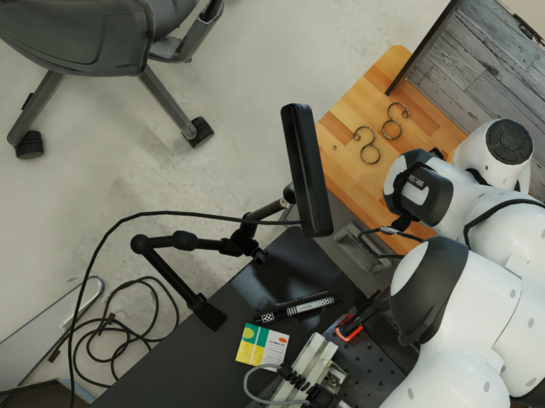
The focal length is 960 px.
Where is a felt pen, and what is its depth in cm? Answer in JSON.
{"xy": [279, 315], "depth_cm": 145.4}
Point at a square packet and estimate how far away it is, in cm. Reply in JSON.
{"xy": [267, 352], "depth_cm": 145.1}
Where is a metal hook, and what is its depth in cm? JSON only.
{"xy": [403, 116], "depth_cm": 170.9}
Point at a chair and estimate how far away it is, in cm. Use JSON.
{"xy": [42, 33], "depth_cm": 169.4}
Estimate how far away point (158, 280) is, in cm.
218.2
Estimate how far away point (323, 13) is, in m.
2.36
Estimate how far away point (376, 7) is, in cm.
237.7
